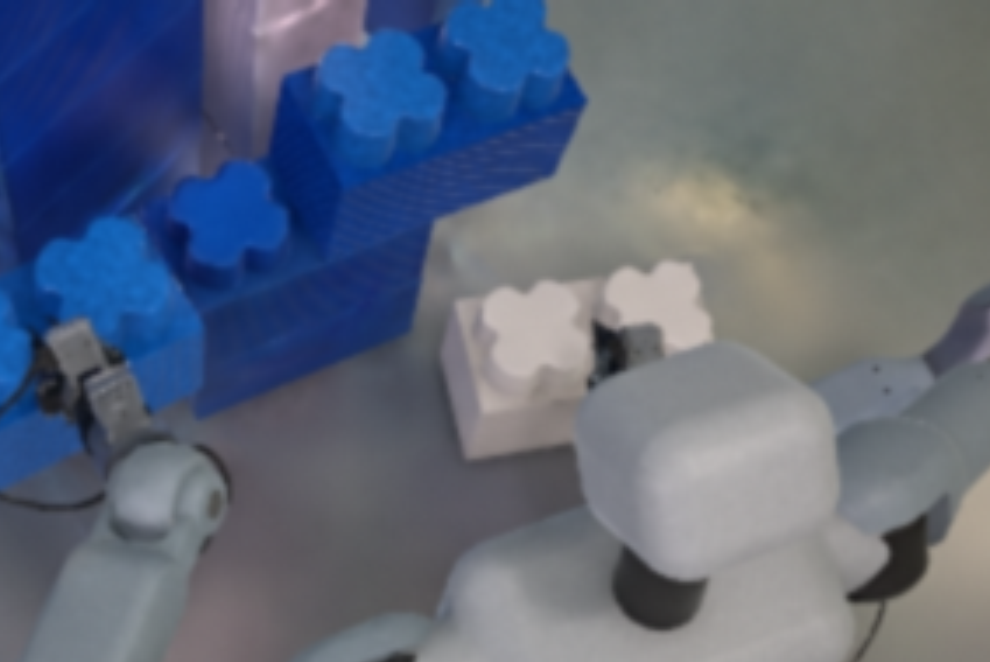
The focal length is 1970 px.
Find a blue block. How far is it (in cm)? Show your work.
Pixel: (432, 124)
Edges: (276, 172), (566, 65)
Size in the image = √((566 - 276)² + (172 - 65)²) = 309 px
True size ≈ 34.0 cm
Depth = focal length × true size / size in the image = 1970 × 34.0 / 309 = 216.8 cm
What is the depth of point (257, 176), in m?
2.15
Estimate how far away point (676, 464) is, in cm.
127.8
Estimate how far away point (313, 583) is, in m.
2.38
